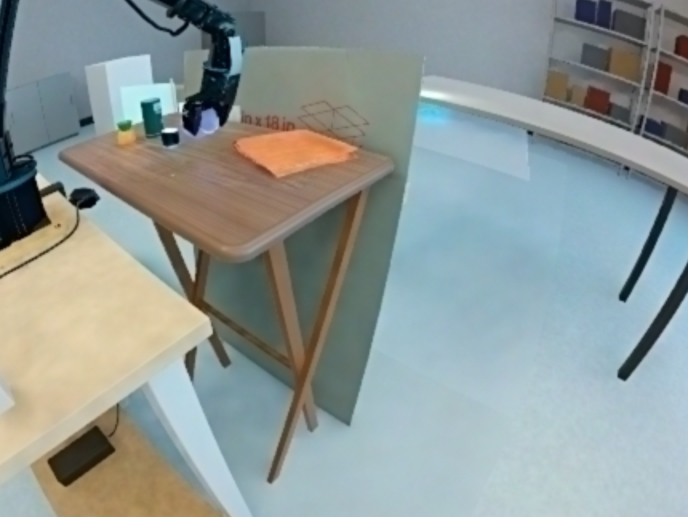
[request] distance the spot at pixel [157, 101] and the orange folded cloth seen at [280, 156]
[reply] 0.306 m.
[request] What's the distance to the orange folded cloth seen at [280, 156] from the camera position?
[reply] 0.514 m.
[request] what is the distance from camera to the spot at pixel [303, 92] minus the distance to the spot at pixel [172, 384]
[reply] 0.332 m.
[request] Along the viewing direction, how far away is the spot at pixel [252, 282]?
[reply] 0.902 m.
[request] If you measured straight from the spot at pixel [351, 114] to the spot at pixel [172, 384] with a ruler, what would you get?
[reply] 0.484 m.
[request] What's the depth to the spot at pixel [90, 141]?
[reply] 0.627 m.
